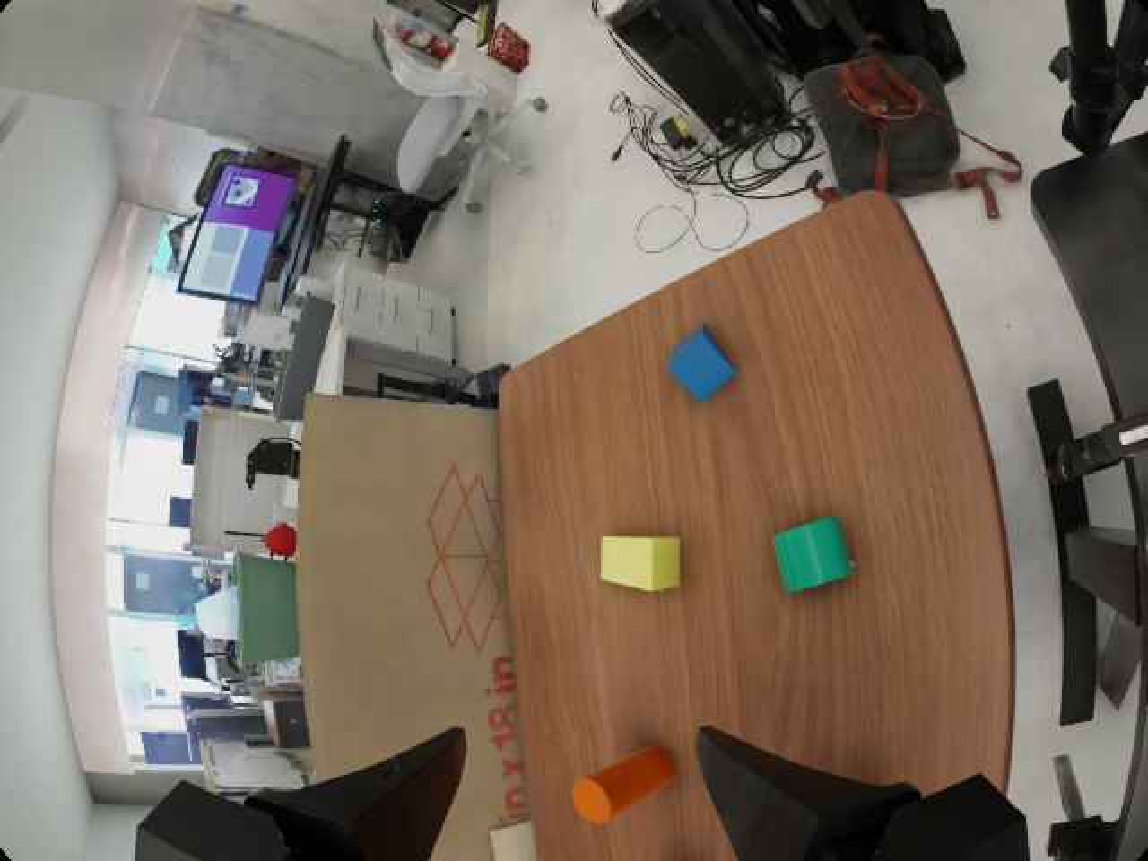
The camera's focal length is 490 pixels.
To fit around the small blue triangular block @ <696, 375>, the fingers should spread 0.031m.
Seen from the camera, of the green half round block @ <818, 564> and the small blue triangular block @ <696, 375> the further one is the small blue triangular block.
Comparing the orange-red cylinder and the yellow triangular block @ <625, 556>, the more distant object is the yellow triangular block.
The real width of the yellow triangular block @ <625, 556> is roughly 0.029m.
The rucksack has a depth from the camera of 0.715m.
